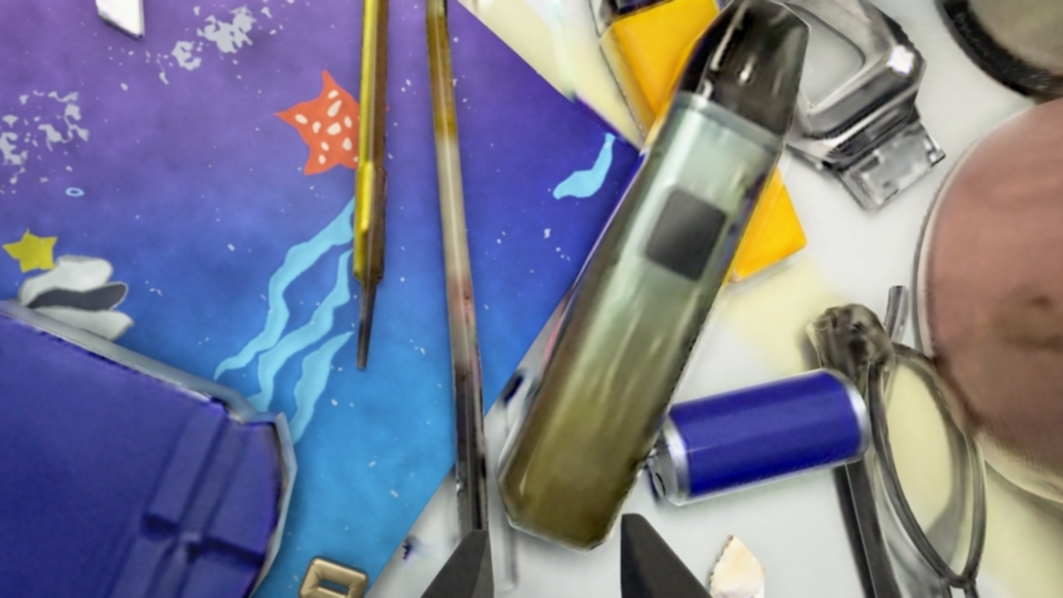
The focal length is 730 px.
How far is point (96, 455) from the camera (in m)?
0.121
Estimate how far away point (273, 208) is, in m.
0.142
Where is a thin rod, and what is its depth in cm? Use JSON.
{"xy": [438, 71], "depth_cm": 14.6}
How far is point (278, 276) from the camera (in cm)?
14.2
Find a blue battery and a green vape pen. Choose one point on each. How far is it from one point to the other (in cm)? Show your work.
Blue battery: pixel (765, 441), depth ≈ 14.9 cm
Green vape pen: pixel (614, 316), depth ≈ 14.1 cm
Offset across the image ≈ 4.1 cm
Depth offset = 14.9 - 14.1 = 0.8 cm
Distance = √(offset across the image² + depth offset²) = √(4.1² + 0.8²) = 4.2 cm
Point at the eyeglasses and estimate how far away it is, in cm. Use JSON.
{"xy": [899, 411], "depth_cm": 16.3}
